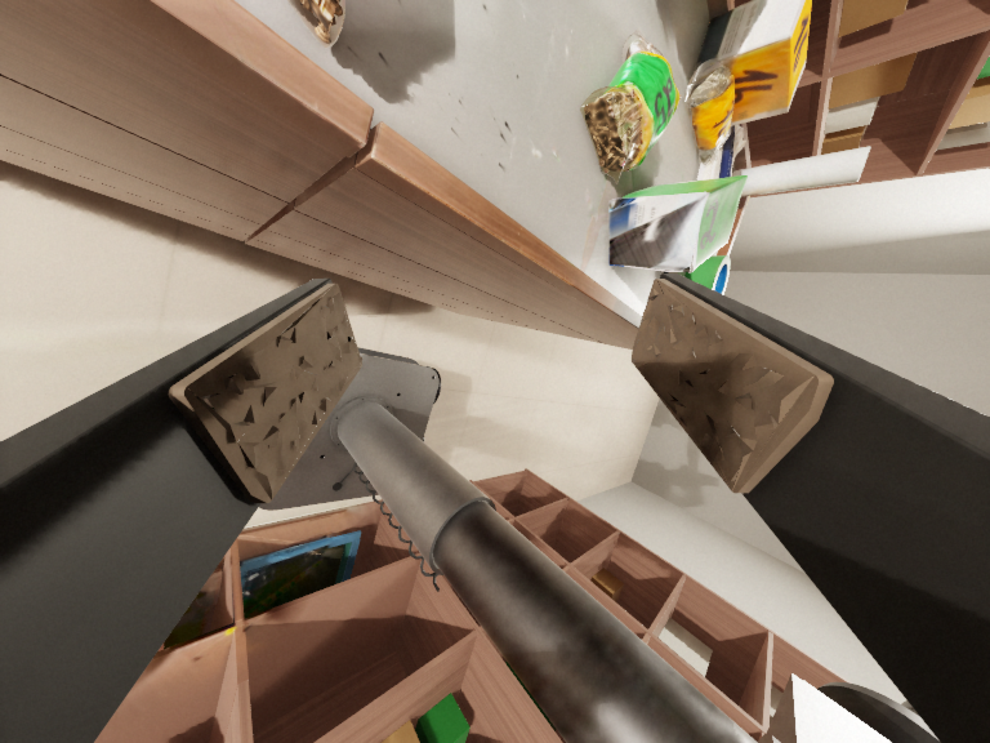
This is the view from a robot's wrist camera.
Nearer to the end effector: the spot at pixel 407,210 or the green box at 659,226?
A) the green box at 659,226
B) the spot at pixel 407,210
B

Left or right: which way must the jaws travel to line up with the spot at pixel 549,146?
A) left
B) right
B

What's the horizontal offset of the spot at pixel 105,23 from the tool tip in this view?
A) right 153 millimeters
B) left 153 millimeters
B

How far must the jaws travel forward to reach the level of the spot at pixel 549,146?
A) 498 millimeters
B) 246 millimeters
B

